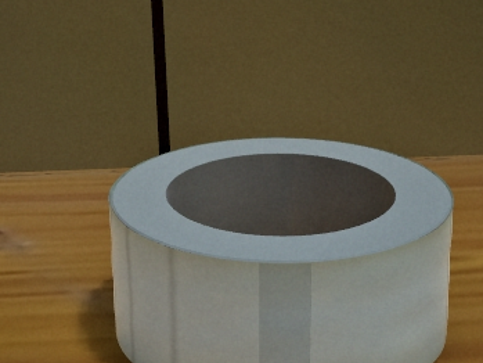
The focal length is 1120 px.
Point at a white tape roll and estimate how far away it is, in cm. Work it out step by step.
Location: (307, 304)
Opposite edges: (112, 272), (449, 272)
Apparent size = 449 - 112 = 337 px
Real size ~ 10.7 cm
Distance from the camera = focal length * real size / apparent size = 1120 * 10.7 / 337 = 35.6 cm
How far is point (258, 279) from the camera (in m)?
0.323
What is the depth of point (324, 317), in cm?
32.8
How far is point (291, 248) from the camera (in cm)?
33.0
